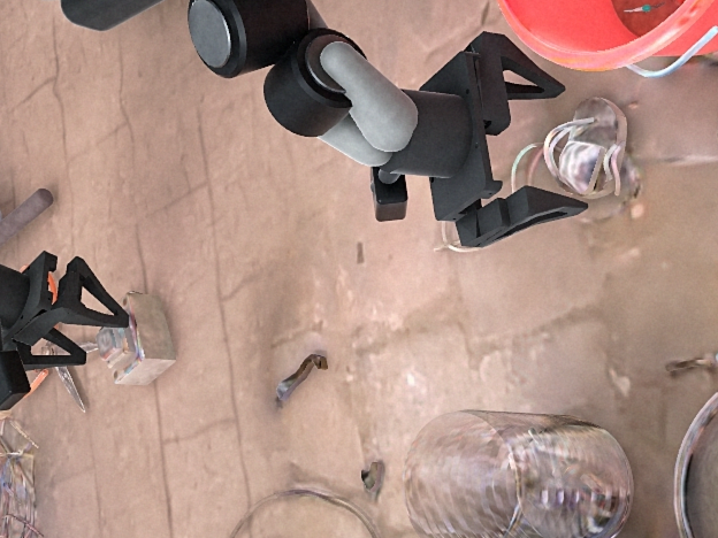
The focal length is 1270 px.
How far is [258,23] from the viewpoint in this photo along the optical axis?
79.1cm

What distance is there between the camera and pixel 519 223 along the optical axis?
848 millimetres

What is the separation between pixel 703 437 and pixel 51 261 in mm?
632

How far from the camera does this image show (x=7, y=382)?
3.591 ft

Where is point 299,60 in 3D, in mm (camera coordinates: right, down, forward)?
(-37, -132, 801)

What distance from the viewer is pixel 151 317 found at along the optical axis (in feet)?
4.093

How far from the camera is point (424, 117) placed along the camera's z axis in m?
0.827

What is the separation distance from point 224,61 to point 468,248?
0.285 m

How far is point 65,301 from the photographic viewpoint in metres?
1.133

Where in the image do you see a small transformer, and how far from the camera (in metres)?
[137,344], 1.223 metres

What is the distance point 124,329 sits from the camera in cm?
122.8

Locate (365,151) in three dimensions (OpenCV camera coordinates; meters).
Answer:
(0.004, -0.078, 0.839)

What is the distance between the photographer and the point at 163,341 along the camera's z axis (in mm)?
1242
